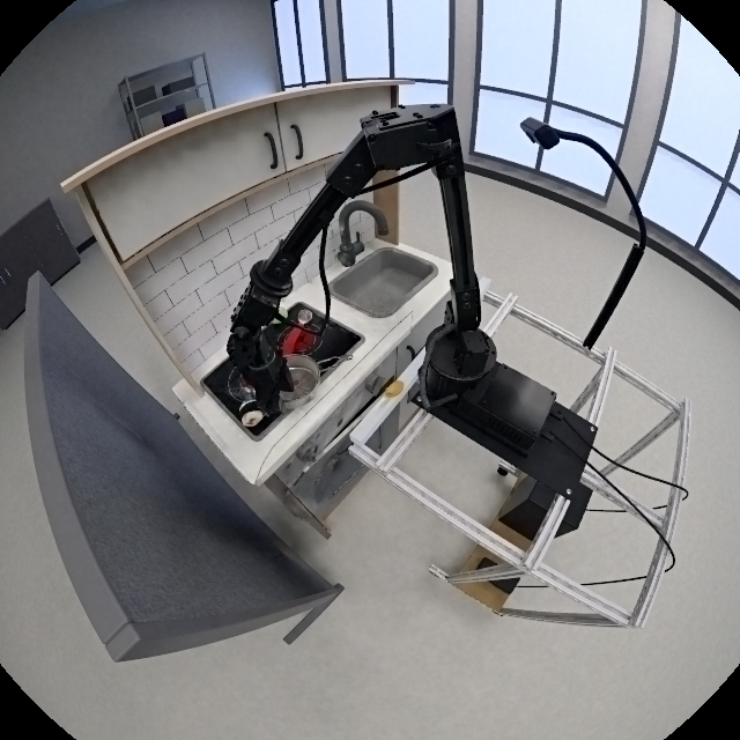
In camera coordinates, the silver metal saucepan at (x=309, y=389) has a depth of 544 millimeters.
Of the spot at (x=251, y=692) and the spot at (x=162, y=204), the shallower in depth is the spot at (x=162, y=204).
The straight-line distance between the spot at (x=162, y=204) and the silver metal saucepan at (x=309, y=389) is 372 millimeters.
